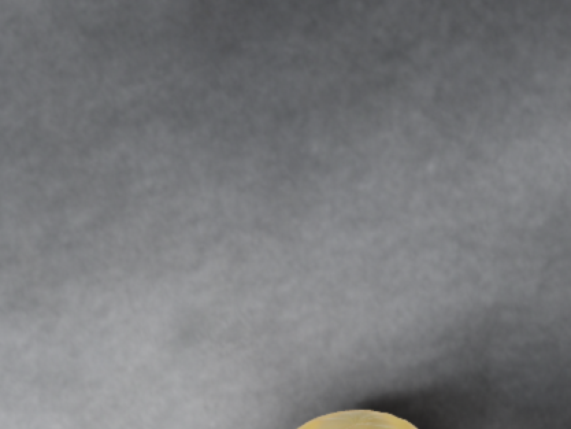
Estimate the camera's range to the spot at pixel column 118, row 111.
Roughly 0.166 metres
Could you estimate how far the spot at pixel column 15, row 398 is from the camera?
Roughly 0.164 metres
Compute the depth of the spot at pixel column 69, row 41 in camera coordinates.
Roughly 0.168 metres
Estimate the camera's range to the spot at pixel column 122, row 273.
Roughly 0.163 metres
how far away is the spot at pixel column 123, row 207 from the spot at pixel column 3, row 309
Roughly 0.036 metres
Could you estimate how far the spot at pixel column 123, row 207 is from the camera?
Roughly 0.164 metres
The spot at pixel column 3, row 309 is how far from the camera?
Roughly 0.166 metres
Depth to the spot at pixel column 7, row 119, please.
Roughly 0.168 metres
